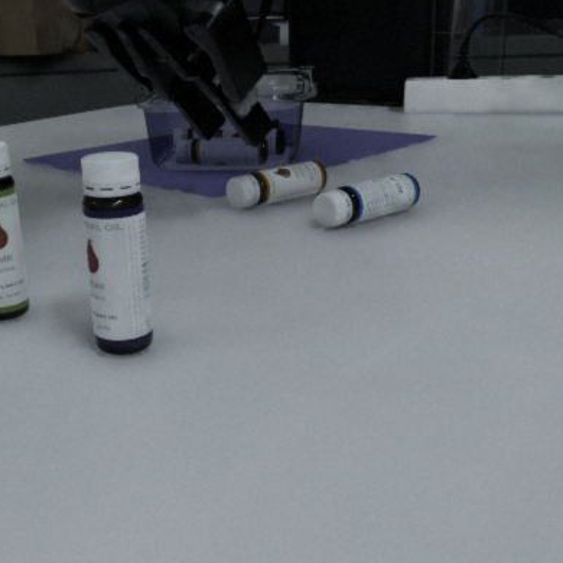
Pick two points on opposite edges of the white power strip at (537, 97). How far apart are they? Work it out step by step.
Physical span ≈ 4.4 cm
Opposite edges: (537, 75), (537, 112)
Apparent span = 112 - 75 = 37 px
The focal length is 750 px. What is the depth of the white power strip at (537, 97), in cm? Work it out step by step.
Depth = focal length × physical span / apparent span = 750 × 4.4 / 37 = 89.2 cm
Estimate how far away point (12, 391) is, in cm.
27.4
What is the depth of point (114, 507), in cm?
20.7
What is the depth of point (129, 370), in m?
0.29
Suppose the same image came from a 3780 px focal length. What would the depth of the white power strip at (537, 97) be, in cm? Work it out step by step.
Depth = focal length × physical span / apparent span = 3780 × 4.4 / 37 = 449.5 cm
